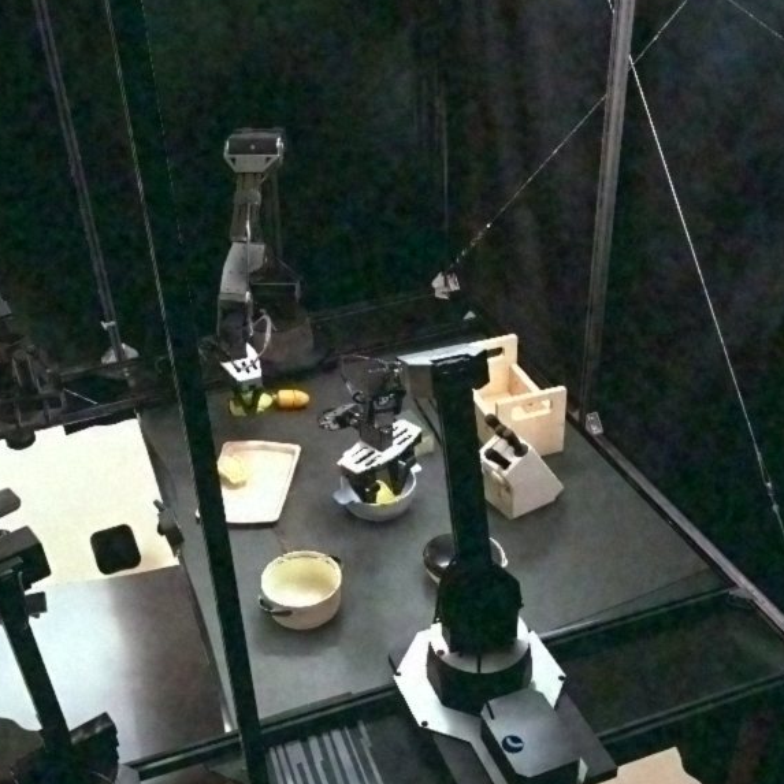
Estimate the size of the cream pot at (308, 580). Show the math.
Physical size ≈ 11.5 cm
Edges: (261, 585), (340, 594)
Size in the image = √((340 - 261)² + (594 - 585)²) = 80 px
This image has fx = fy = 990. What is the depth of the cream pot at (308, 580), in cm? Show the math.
Distance = focal length × physical size / size in the image = 990 × 11.5 / 80 = 142.3 cm
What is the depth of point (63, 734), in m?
1.089
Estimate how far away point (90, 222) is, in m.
1.878
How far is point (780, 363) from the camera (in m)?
1.252
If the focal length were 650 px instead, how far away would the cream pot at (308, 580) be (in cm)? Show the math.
Distance = focal length × physical size / size in the image = 650 × 11.5 / 80 = 93.4 cm
